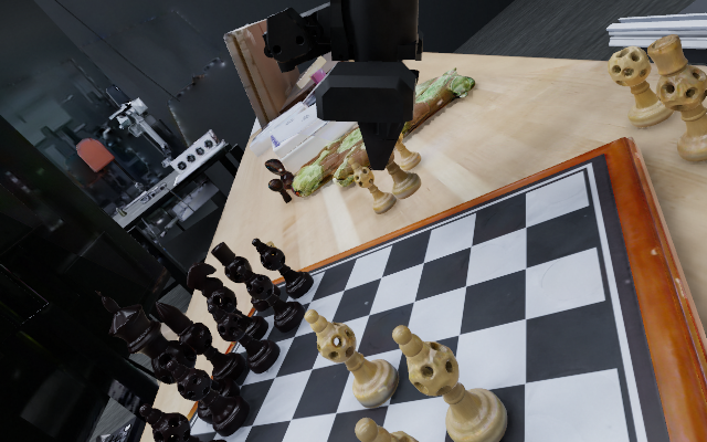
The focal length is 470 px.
Operator: The light pawn at (407, 185) — depth?
[A] 59.8 cm
[B] 28.1 cm
[C] 41.0 cm
[D] 19.3 cm
Robot: [C] 41.0 cm
Operator: So how far away from us is the light chess rook at (685, 95) in this picture?
[A] 18.0 cm
[B] 26.8 cm
Robot: [B] 26.8 cm
Operator: More than 40 cm between the camera and the spot at pixel (319, 419)?
[A] Yes
[B] No
Robot: [B] No
Operator: From where the camera sits, does the dark king at (141, 337) lie nearer than the spot at pixel (678, 43)?
[A] Yes
[B] No
Robot: [B] No
Operator: how far away is the dark pawn at (236, 416) from the camera in this shot
[A] 64.0 cm
[B] 33.4 cm
Robot: [B] 33.4 cm
Operator: Which is farther out, the spot at pixel (557, 358) or the spot at pixel (355, 420)?
[A] the spot at pixel (355, 420)
[B] the spot at pixel (557, 358)
Robot: [A] the spot at pixel (355, 420)
Operator: Range to the spot at pixel (581, 193)?
[A] 29.9 cm
[B] 11.9 cm
[C] 18.8 cm
Robot: [A] 29.9 cm
